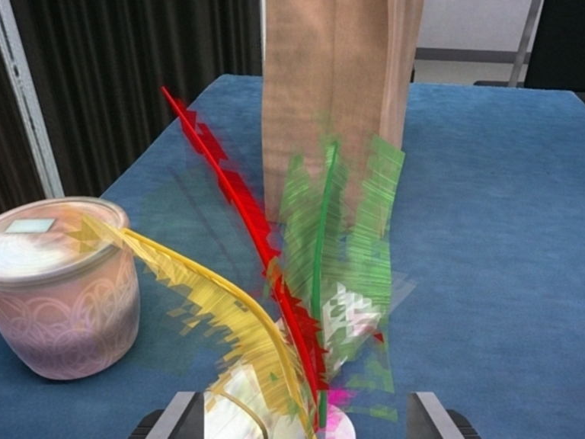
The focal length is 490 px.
Query: camera distance: the colourful toy at (x=224, y=248) less than pixel (x=387, y=71)? Answer yes or no.
Result: Yes.
Query: does pixel (x=288, y=78) sit closer to the lens than pixel (x=448, y=132) does
Answer yes or no.
Result: Yes.
Query: Which one is farther, camera-wise: pixel (x=512, y=142) or pixel (x=554, y=305)?
Result: pixel (x=512, y=142)
Query: Compute the depth of pixel (x=177, y=406) in camera coordinates. (Unit: millimeters) Digits only.
Result: 131
Query: What's the distance between pixel (x=512, y=142) and the colourful toy at (x=224, y=248) (millimeters)? Digits only.
Result: 573
Query: Estimate depth: pixel (x=4, y=321). (Unit: millimeters) Digits only.
Result: 271
